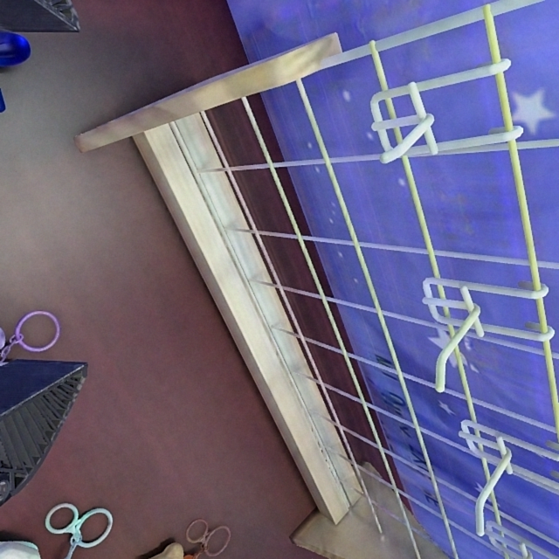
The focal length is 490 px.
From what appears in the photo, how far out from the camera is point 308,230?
488mm

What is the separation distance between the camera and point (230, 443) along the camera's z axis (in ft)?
1.525

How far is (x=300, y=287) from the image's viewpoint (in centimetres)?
49.2

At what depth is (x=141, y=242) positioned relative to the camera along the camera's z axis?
1.261ft

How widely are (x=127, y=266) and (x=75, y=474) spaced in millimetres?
165

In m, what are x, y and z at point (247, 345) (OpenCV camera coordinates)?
(-0.028, 0.057, 0.423)

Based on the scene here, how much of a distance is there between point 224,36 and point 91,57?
4.49 inches

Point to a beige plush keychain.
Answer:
(169,552)

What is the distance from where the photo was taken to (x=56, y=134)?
33.7 cm

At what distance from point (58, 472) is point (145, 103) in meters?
0.287

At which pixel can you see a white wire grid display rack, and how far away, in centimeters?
(167,135), 35.5 centimeters

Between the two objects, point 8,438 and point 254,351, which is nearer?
point 8,438

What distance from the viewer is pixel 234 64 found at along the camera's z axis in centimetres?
41.2

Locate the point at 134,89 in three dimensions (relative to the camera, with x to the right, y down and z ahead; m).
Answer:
(-0.108, -0.142, 0.365)

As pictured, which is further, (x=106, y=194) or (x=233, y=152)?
(x=233, y=152)

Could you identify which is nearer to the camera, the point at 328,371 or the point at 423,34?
the point at 423,34

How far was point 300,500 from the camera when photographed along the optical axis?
21.01 inches

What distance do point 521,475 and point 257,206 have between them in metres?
0.291

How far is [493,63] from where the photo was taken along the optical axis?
16.6 centimetres

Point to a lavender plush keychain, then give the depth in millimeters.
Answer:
(17, 334), 336 millimeters

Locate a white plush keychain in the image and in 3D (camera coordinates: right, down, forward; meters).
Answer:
(73, 531), at (-0.158, 0.194, 0.376)
